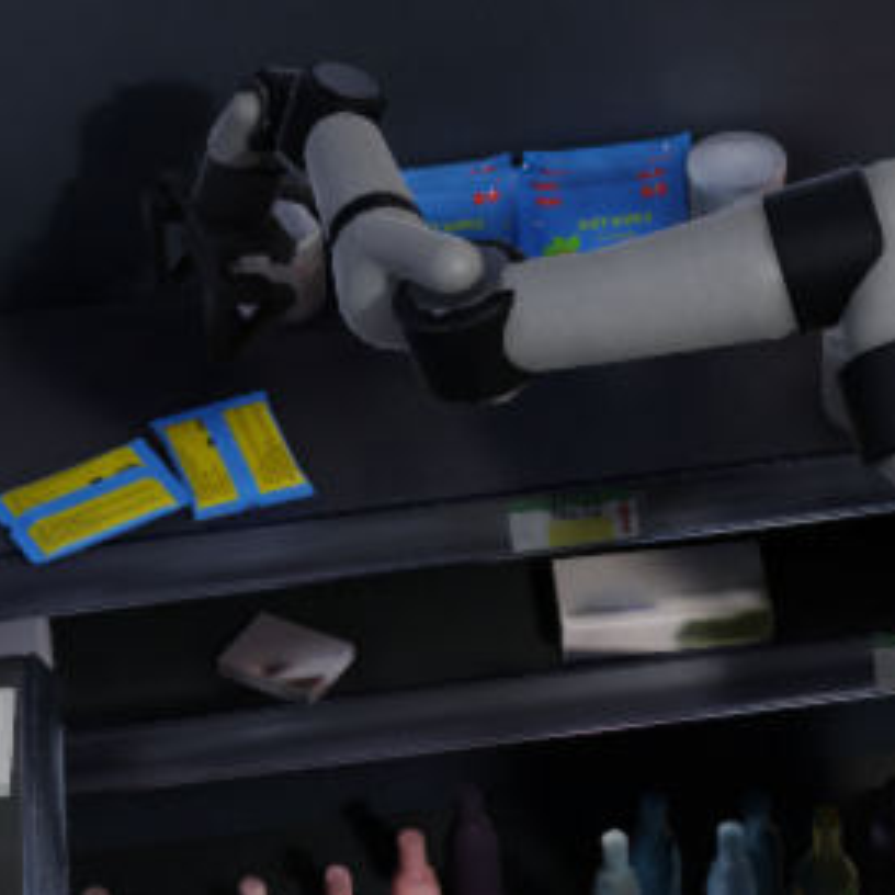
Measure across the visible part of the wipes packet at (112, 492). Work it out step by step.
Real span ≈ 12.7 cm
Edges: (9, 533), (170, 470)
Apparent span = √((170 - 9)² + (533 - 470)²) = 173 px
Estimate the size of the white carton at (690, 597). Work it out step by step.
Real span ≈ 15.7 cm
Edges: (556, 610), (766, 590)
Apparent span = √((766 - 556)² + (610 - 590)²) = 211 px
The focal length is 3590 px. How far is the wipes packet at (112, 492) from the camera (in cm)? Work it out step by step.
Depth = focal length · real span / apparent span = 3590 · 12.7 / 173 = 263.5 cm
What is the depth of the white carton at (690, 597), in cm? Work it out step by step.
Depth = focal length · real span / apparent span = 3590 · 15.7 / 211 = 267.1 cm
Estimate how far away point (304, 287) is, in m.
2.717
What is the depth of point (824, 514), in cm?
255.8
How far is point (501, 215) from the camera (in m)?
2.723
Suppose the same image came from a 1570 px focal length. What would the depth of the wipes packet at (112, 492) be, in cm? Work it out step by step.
Depth = focal length · real span / apparent span = 1570 · 12.7 / 173 = 115.3 cm
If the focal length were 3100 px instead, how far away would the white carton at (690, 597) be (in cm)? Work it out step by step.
Depth = focal length · real span / apparent span = 3100 · 15.7 / 211 = 230.7 cm
